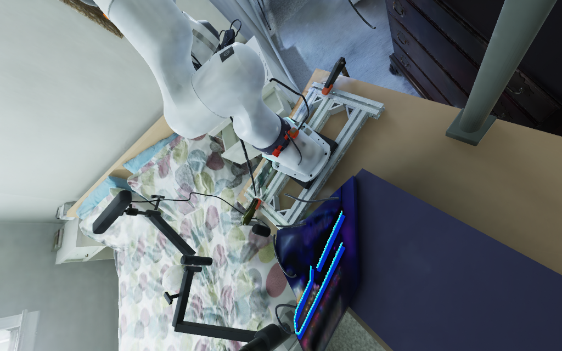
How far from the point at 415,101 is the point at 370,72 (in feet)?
3.313

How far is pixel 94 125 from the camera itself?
1345 mm

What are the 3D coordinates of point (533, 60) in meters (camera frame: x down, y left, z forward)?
(-0.245, -0.535, 0.450)

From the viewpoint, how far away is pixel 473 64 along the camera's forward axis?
0.629m

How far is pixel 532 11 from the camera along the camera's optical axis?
229 mm

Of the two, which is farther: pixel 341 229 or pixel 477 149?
pixel 477 149

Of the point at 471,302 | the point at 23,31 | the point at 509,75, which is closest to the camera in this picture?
the point at 509,75

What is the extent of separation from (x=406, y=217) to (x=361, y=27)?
1676 mm

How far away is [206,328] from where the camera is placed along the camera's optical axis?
1.845 feet

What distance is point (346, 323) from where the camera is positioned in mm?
1201

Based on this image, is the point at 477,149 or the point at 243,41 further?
the point at 243,41

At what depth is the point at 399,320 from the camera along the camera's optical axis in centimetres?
38.8

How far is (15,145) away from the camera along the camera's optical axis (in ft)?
4.245

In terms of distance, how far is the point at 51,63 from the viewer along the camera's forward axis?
3.256 ft

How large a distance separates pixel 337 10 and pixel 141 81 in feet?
5.148

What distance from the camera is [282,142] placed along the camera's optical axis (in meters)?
0.590

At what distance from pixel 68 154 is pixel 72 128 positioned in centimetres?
29.2

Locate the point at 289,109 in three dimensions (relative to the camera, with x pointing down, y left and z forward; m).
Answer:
(-0.330, -0.043, 1.068)

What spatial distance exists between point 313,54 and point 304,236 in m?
1.717

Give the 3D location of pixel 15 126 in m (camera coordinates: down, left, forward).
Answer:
(-0.274, 1.498, 1.198)

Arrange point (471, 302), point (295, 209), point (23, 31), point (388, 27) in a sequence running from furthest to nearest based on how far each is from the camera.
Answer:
1. point (388, 27)
2. point (23, 31)
3. point (295, 209)
4. point (471, 302)

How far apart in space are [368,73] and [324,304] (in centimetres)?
150.4

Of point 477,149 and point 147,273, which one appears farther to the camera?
point 147,273
